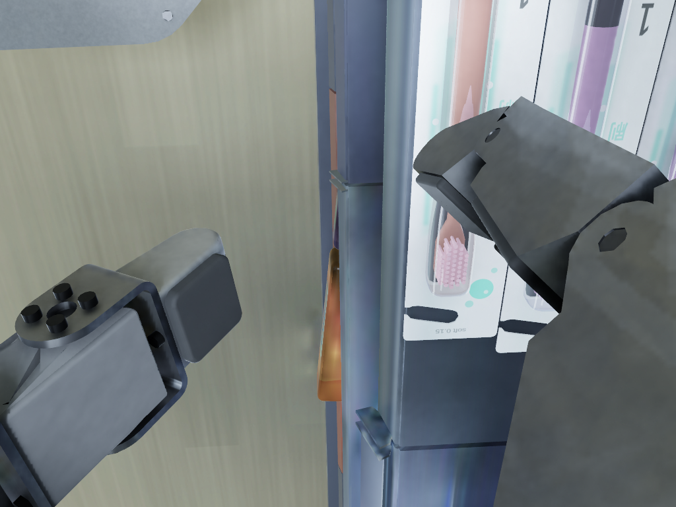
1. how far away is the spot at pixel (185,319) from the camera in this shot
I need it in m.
0.152
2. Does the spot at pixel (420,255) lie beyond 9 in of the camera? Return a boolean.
True
